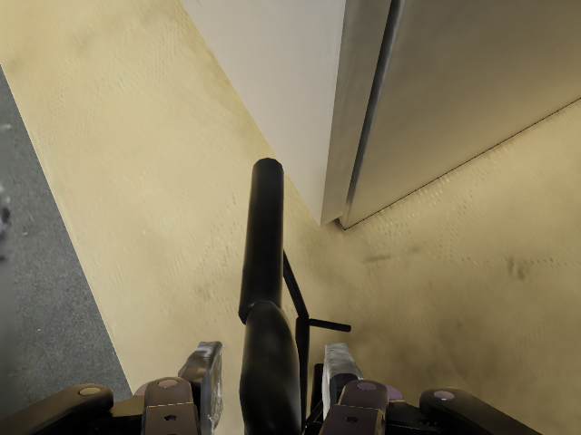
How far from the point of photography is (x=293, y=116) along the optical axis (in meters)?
0.293

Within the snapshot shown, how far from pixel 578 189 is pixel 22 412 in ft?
1.396

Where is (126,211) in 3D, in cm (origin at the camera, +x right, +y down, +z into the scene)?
(-12.8, -0.5, 43.1)

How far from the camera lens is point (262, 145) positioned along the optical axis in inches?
17.66

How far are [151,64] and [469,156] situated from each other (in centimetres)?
27.8

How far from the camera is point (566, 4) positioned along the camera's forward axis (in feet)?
0.862

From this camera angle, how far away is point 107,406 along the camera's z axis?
0.446 feet

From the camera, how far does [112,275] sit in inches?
16.32

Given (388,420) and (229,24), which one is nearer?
(388,420)

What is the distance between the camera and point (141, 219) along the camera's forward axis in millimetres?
429

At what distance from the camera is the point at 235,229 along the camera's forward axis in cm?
42.5

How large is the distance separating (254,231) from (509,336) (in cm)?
26.5

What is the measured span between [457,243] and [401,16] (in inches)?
10.23

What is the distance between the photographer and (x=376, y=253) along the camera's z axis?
417 mm

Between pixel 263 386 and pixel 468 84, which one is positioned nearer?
pixel 263 386

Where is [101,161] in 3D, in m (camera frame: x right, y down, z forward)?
(-0.153, -0.045, 0.446)

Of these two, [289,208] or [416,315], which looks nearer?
[416,315]

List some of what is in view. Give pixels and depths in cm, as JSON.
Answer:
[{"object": "small black tripod", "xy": [283, 401], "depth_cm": 15.1}]
